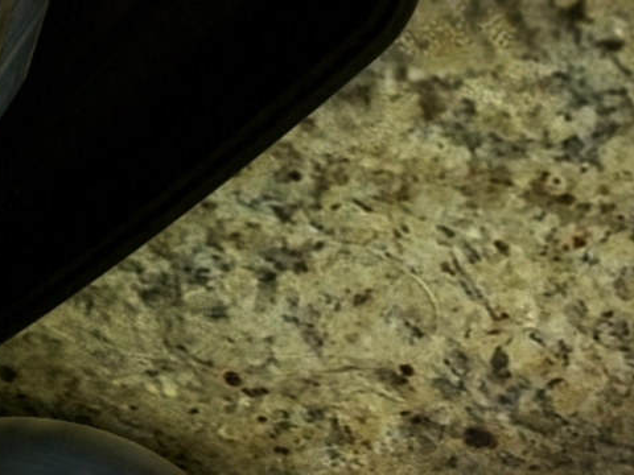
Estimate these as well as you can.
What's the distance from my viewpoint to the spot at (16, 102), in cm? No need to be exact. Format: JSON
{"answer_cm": 29}

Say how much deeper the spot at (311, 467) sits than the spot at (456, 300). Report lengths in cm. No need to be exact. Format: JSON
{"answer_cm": 6}

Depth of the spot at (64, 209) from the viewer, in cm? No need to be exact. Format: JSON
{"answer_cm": 30}

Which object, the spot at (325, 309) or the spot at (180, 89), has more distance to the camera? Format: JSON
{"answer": "spot at (325, 309)"}

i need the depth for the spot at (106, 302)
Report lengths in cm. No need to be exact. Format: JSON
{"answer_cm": 34}

